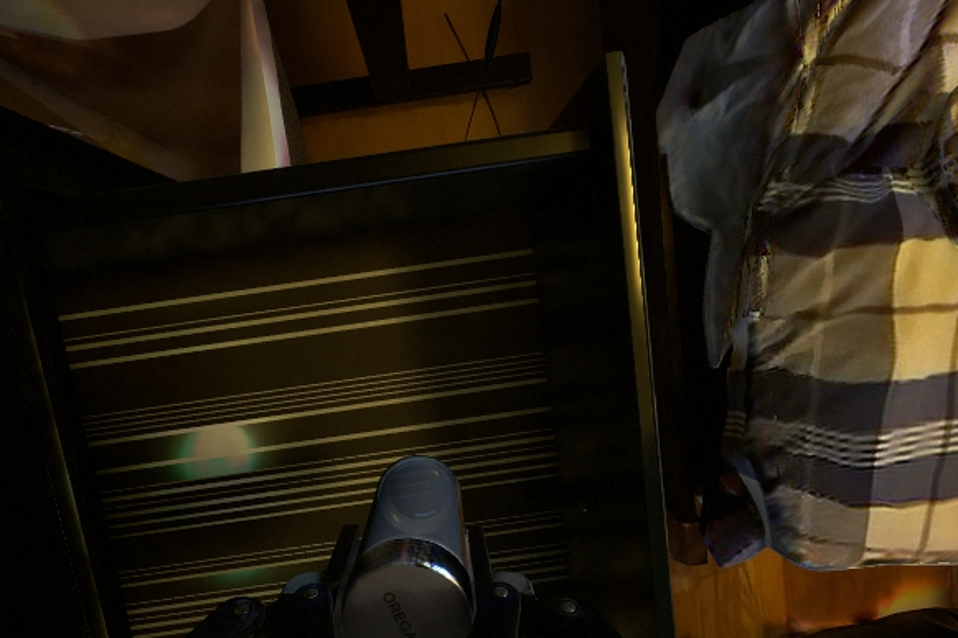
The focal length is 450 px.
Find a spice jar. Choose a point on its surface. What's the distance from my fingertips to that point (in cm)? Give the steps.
Where the fingertips would meet: at (412, 543), depth: about 18.2 cm
Spice jar: at (399, 500), depth: about 18.3 cm
Forward = object depth - fingertip depth = 18.3 - 18.2 = 0.1 cm
Right of the fingertips: about -0.5 cm
Down from the fingertips: about -1.7 cm
Total distance = sqrt(forward^2 + right^2 + down^2) = sqrt(0.1^2 + (-0.5)^2 + (-1.7)^2) = 1.8 cm
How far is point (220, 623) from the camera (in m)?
0.123
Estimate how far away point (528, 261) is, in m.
0.356
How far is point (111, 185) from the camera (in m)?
0.258
